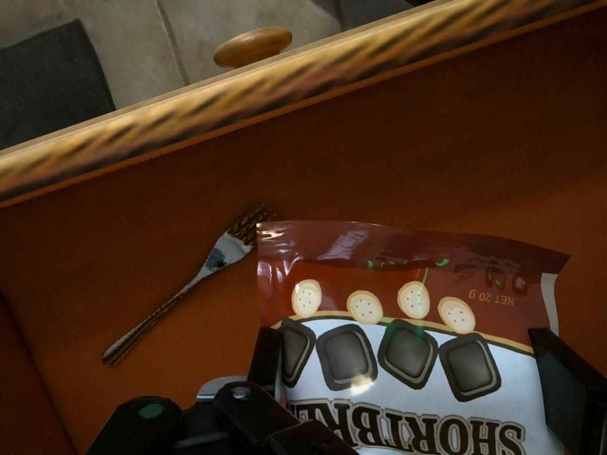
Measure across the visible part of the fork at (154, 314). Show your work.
Physical span ≈ 14.4 cm
Edges: (101, 361), (239, 239)
Apparent span = √((239 − 101)² + (361 − 239)²) = 184 px
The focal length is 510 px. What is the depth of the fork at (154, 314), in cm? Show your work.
Distance = focal length × physical span / apparent span = 510 × 14.4 / 184 = 39.9 cm
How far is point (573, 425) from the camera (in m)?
0.127
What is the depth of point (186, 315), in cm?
37.9
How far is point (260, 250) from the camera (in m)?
0.163
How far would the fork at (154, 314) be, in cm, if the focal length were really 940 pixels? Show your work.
Distance = focal length × physical span / apparent span = 940 × 14.4 / 184 = 73.6 cm
